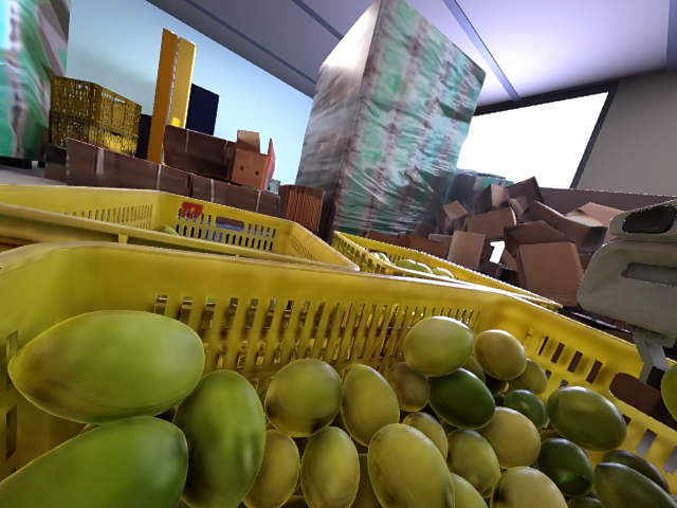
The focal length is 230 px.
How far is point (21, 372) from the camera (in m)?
0.09
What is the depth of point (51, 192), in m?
0.26
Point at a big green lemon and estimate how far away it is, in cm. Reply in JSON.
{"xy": [138, 374], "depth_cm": 11.3}
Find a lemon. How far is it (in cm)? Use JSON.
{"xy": [376, 400], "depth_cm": 19.7}
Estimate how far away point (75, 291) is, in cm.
13.6
